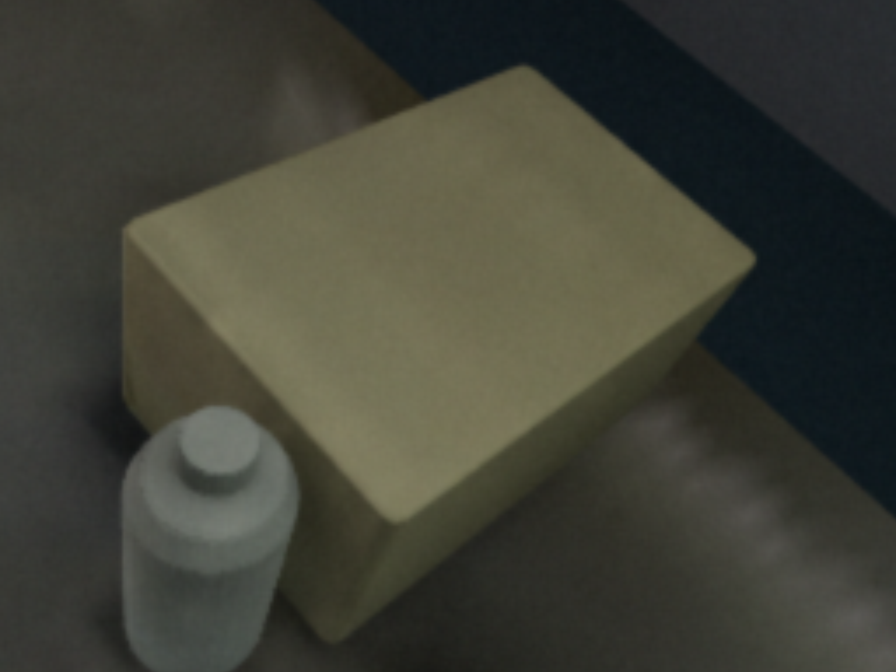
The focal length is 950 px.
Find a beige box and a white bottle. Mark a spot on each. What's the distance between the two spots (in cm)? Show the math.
Beige box: pixel (386, 383), depth ≈ 44.4 cm
White bottle: pixel (229, 554), depth ≈ 38.2 cm
Offset across the image ≈ 9.0 cm
Depth offset = 44.4 - 38.2 = 6.2 cm
Total distance = sqrt(offset across the image^2 + depth offset^2) = sqrt(9.0^2 + 6.2^2) = 10.9 cm
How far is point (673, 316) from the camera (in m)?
0.521
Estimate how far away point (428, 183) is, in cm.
53.3
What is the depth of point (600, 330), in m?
0.500
